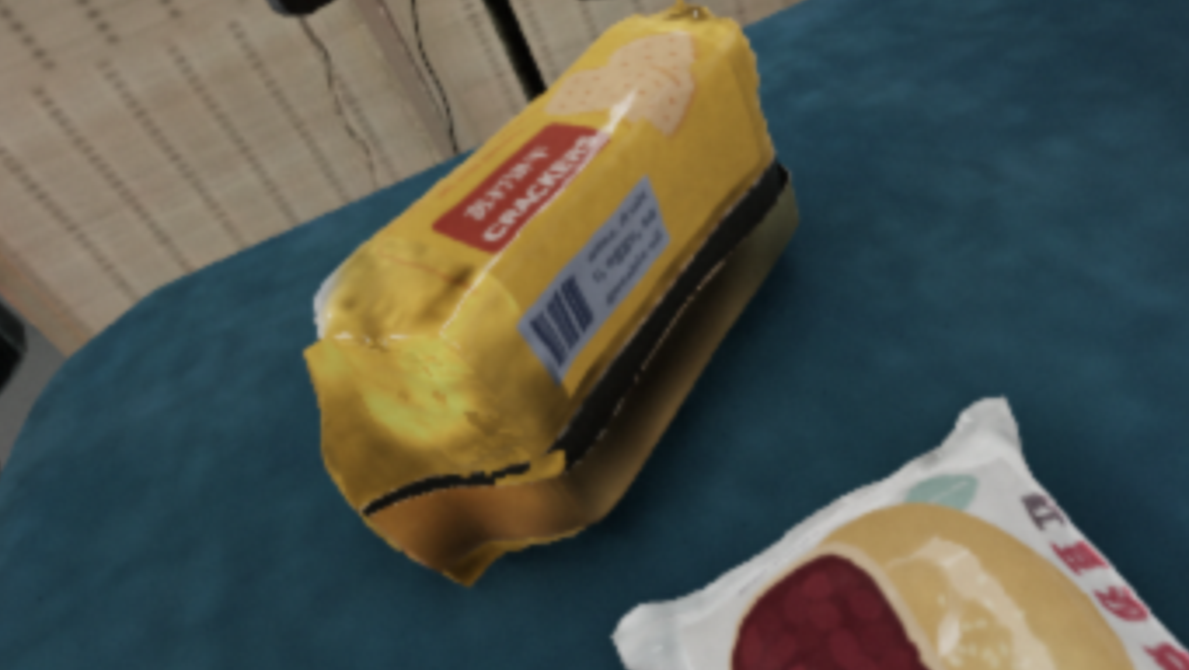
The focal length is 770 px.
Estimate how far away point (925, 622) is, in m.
0.120
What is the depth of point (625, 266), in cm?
17.6
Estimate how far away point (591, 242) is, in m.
0.165
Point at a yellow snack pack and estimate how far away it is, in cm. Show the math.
Position in the image: (664, 214)
Endpoints: (348, 499), (767, 131)
Size in the image = √((767 - 348)² + (499 - 131)²) = 558 px
Physical size ≈ 13.5 cm
Depth = focal length · physical size / size in the image = 770 · 13.5 / 558 = 18.6 cm
